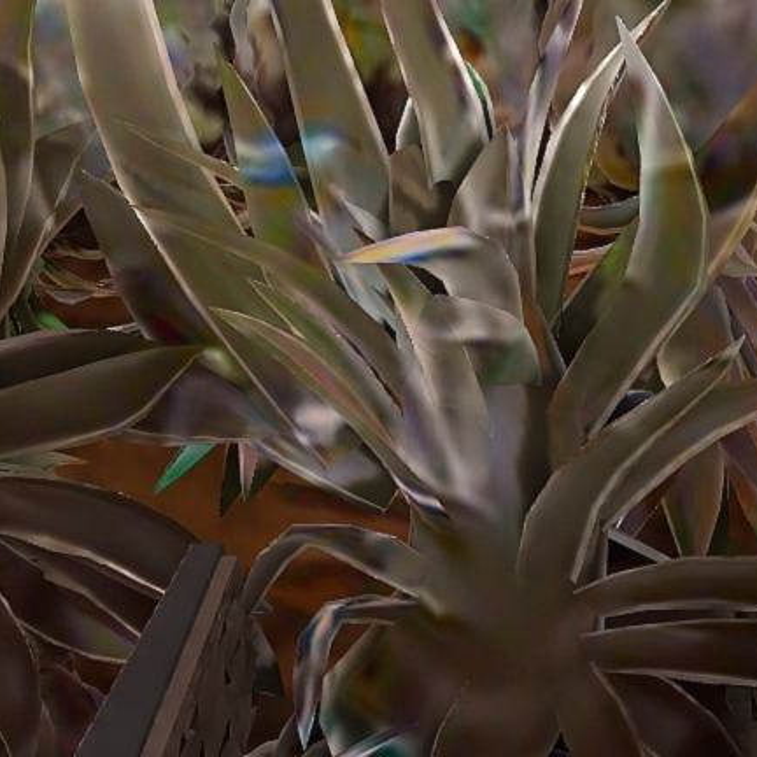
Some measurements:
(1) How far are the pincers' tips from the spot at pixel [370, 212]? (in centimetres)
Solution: 5.9 cm
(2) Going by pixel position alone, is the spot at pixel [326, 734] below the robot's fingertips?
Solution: yes
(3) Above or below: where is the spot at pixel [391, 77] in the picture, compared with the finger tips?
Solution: above
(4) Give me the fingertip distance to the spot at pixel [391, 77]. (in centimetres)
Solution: 13.9 cm
